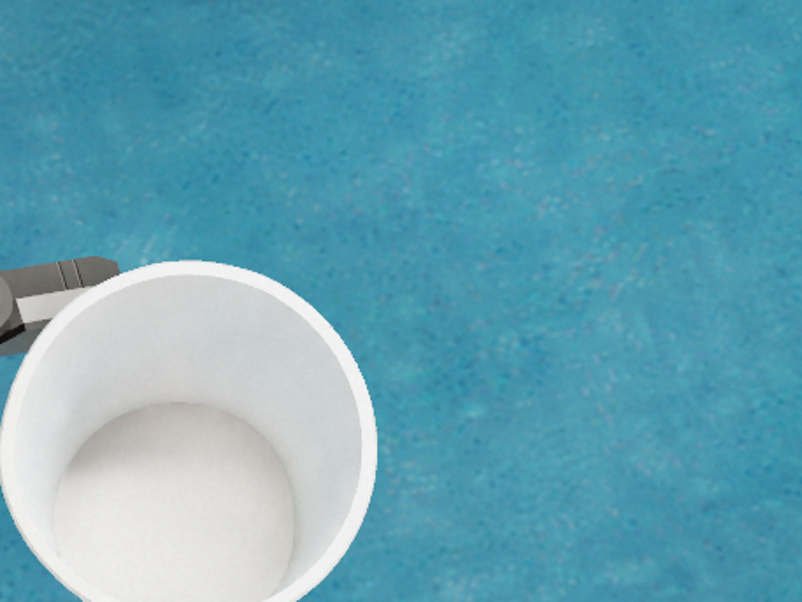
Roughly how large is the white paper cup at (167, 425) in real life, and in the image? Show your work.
Actual size ≈ 7.4 cm
Opposite edges: (56, 314), (321, 579)
Apparent size = √((321 - 56)² + (579 - 314)²) = 375 px
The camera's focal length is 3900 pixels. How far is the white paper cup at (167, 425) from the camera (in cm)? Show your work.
Depth = focal length × actual size / apparent size = 3900 × 7.4 / 375 = 77.0 cm
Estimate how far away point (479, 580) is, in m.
0.962
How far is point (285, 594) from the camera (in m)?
0.762
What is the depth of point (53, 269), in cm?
78.4
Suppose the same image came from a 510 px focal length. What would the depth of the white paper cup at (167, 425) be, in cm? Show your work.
Depth = focal length × actual size / apparent size = 510 × 7.4 / 375 = 10.1 cm
